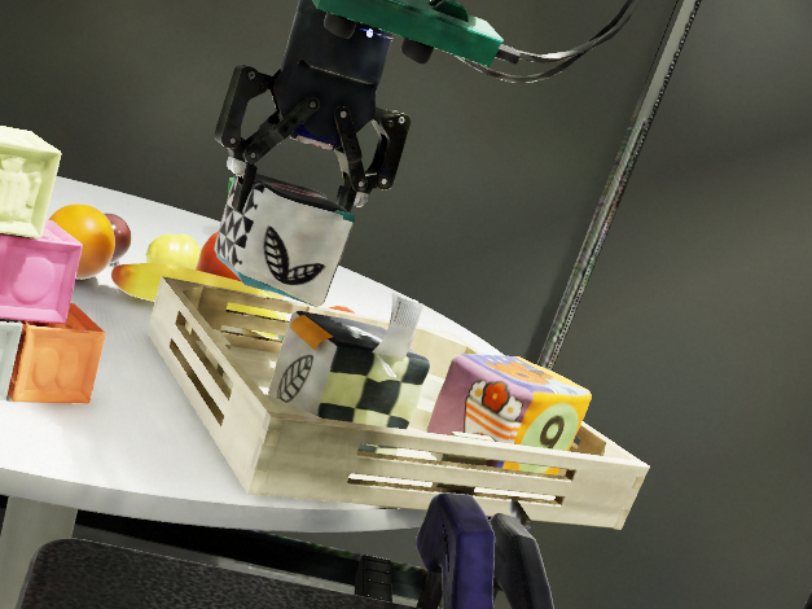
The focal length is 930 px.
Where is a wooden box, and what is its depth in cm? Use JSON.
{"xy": [281, 454], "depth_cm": 54.8}
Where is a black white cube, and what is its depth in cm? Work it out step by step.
Location: (279, 215)
Edges: (221, 219), (341, 256)
Span in pixels = sqrt((341 - 221)^2 + (256 - 219)^2) = 126 px
Real span ≈ 10.1 cm
Depth = focal length * real span / span in pixels = 930 * 10.1 / 126 = 74.5 cm
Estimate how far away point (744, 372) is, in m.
1.74
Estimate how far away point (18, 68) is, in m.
1.50
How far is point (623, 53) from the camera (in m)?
1.56
